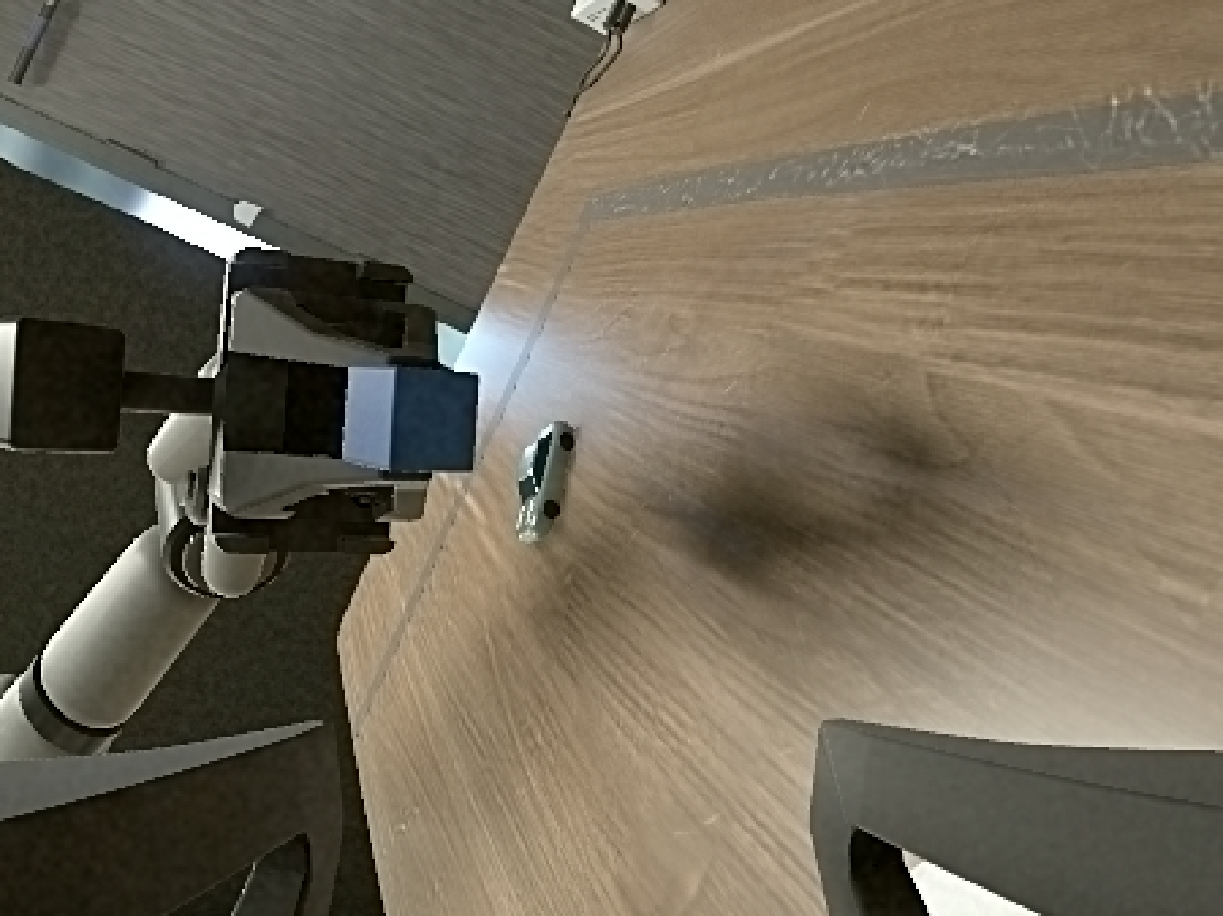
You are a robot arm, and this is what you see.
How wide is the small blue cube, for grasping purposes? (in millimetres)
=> 34
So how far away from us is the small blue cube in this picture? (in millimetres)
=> 232
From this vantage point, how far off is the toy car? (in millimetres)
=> 537
